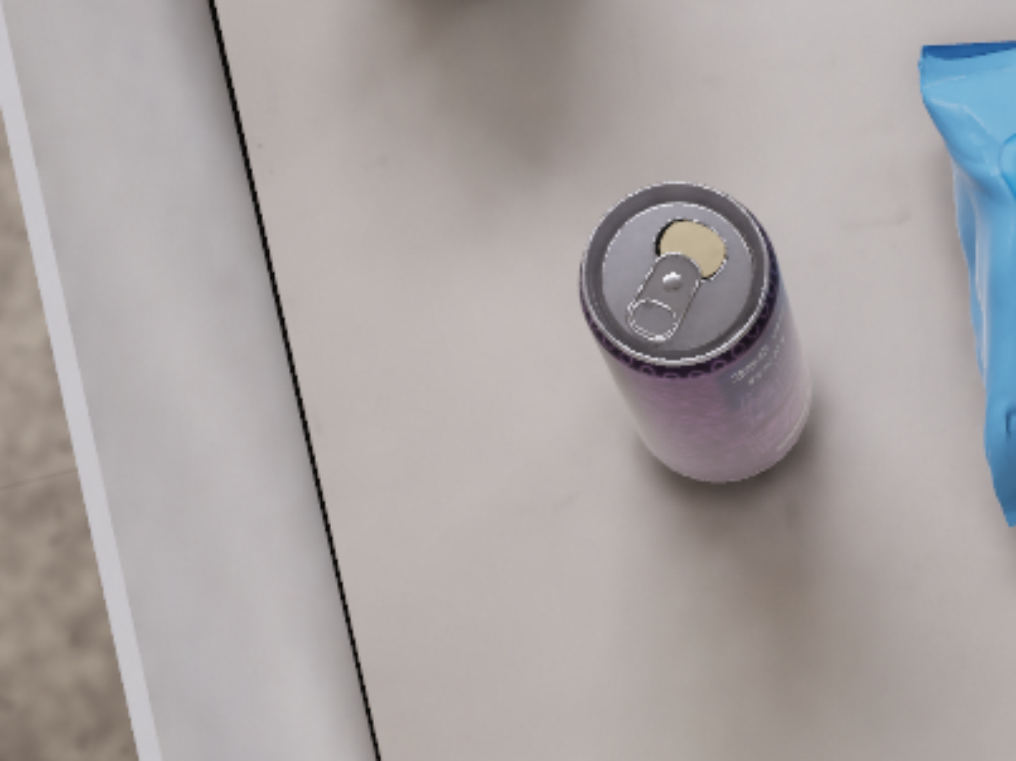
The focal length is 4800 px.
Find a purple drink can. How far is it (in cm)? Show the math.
Location: (694, 346)
Edge pixels: (610, 372), (786, 290)
Apparent span = sqrt((786 - 610)**2 + (372 - 290)**2) = 194 px
Physical span ~ 5.6 cm
Distance = focal length * physical span / apparent span = 4800 * 5.6 / 194 = 138.6 cm
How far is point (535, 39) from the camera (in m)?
1.51
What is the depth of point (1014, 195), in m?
1.42
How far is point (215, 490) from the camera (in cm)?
126.4
